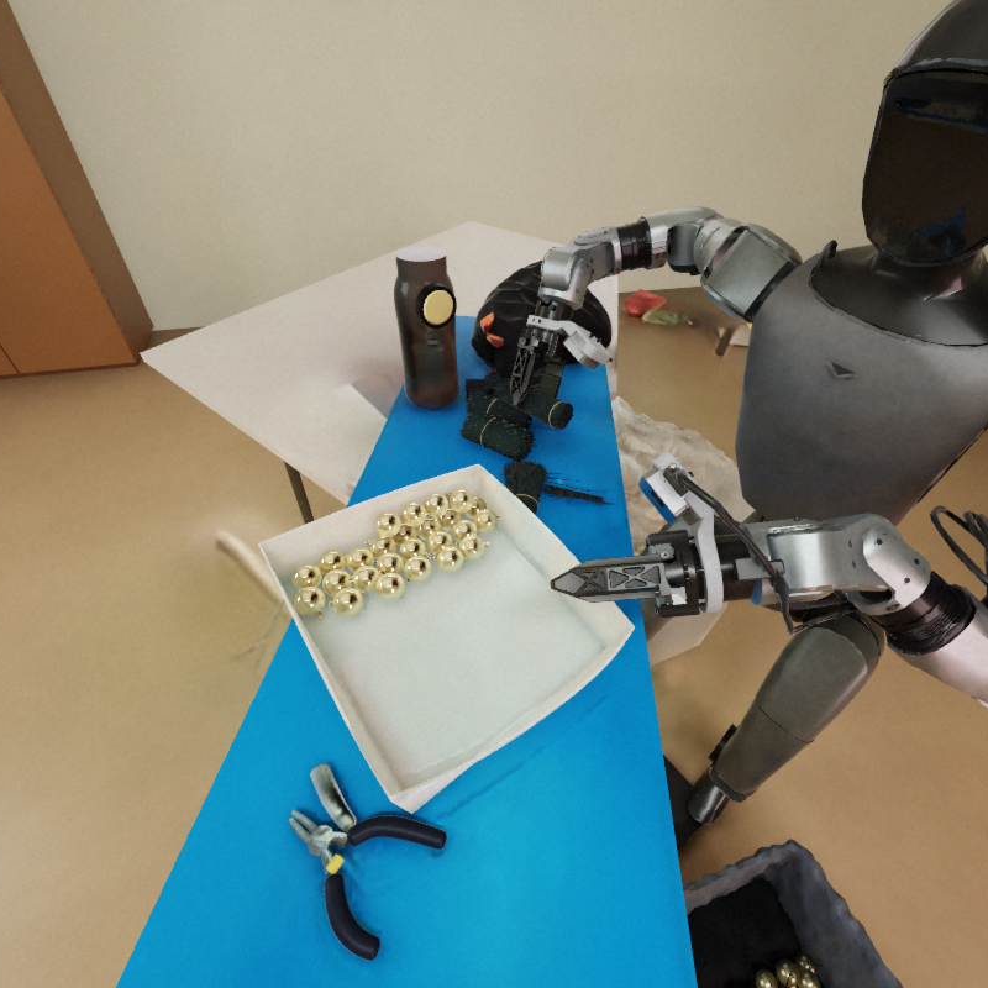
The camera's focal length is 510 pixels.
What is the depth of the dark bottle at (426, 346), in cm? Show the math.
Actual span ≈ 25.8 cm
Opposite edges: (423, 247), (428, 411)
Span in pixels = √((428 - 423)² + (411 - 247)²) = 164 px
Distance = focal length × actual span / span in pixels = 510 × 25.8 / 164 = 80.2 cm
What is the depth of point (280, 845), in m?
0.40
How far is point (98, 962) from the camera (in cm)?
87.0
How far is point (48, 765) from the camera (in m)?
1.10
